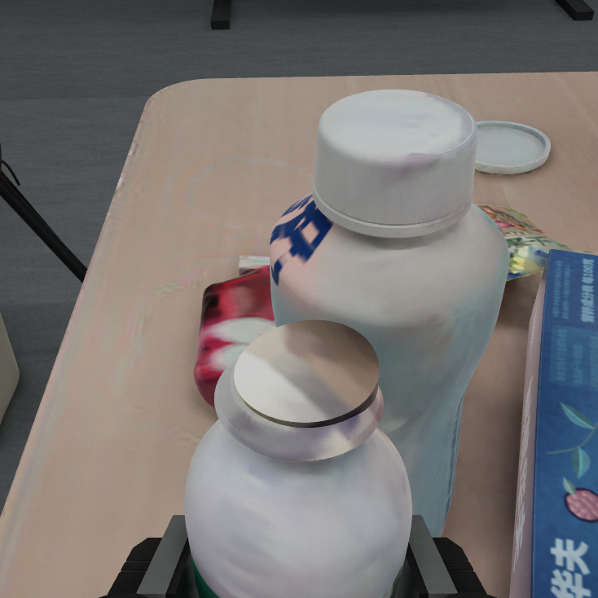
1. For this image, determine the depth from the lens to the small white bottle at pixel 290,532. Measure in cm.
10.8 cm.
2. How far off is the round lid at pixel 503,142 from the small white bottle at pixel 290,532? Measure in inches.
18.1 in.
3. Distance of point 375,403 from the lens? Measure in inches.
4.3 in.
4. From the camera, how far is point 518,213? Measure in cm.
39.3 cm.
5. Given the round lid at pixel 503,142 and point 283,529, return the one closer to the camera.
Point 283,529.
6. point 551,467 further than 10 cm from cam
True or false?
True.
